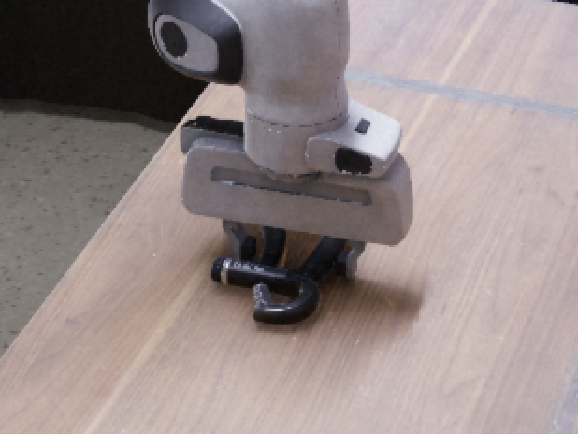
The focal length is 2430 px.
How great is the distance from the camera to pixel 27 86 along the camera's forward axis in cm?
404.5

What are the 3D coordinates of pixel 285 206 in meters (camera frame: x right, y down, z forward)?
(-0.003, -0.009, 2.081)

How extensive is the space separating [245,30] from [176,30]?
2.56 inches

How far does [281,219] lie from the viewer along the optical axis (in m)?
2.089

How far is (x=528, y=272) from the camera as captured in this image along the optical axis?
2.131 meters

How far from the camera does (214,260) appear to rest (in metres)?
2.109

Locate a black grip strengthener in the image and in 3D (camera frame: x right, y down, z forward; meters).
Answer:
(275, 247), at (-0.011, 0.027, 2.126)

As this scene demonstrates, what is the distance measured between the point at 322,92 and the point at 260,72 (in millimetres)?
54

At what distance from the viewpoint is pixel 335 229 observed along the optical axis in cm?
207.8

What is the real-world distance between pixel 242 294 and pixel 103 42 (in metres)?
1.909

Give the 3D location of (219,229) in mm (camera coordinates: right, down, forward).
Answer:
(-62, 11, 2192)

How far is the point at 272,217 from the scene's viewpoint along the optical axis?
209.1 centimetres

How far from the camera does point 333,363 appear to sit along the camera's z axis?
2019 millimetres

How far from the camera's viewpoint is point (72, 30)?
3967 millimetres
